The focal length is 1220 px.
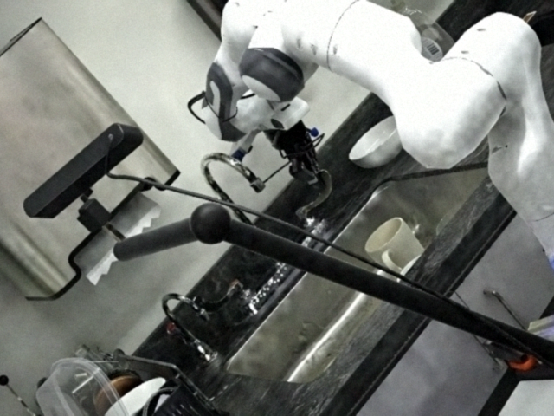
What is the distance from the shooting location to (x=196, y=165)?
2.454m

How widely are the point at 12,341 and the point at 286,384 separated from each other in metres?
0.563

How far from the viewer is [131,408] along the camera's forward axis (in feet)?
6.634

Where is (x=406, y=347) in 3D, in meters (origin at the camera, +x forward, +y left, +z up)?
(1.949, -0.207, -0.222)

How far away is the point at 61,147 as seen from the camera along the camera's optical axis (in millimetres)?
2119

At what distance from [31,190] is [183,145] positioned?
17.07 inches

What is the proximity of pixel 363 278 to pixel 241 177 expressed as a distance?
48.12 inches

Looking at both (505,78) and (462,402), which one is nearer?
(505,78)

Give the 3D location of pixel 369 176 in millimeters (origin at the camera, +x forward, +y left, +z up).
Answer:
(2554, -193, 66)

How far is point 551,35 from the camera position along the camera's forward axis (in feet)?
8.654

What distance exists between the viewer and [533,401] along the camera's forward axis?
1703 millimetres

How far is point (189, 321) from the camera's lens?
2.408 meters

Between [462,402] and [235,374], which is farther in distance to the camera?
[235,374]

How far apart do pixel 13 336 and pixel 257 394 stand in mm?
501

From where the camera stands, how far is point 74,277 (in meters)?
2.120

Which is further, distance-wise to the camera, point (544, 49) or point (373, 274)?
point (544, 49)

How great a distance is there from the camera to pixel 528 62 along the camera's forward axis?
1.618m
